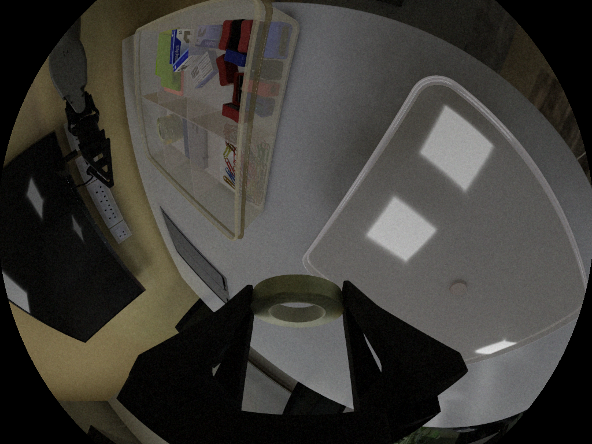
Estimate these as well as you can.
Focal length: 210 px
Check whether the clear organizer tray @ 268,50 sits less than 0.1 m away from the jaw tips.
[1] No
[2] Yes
1
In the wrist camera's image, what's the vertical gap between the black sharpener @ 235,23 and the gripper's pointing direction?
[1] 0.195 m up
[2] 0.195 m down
1
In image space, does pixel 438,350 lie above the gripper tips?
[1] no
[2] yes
1
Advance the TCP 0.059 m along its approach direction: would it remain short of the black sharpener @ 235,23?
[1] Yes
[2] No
1
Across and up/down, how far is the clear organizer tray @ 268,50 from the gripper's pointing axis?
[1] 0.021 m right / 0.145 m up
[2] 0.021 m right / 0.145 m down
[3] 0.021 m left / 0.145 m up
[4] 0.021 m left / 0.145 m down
3
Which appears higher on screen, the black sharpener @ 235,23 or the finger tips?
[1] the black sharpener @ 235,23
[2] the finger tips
1
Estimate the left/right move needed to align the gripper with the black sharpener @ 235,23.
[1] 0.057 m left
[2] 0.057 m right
1
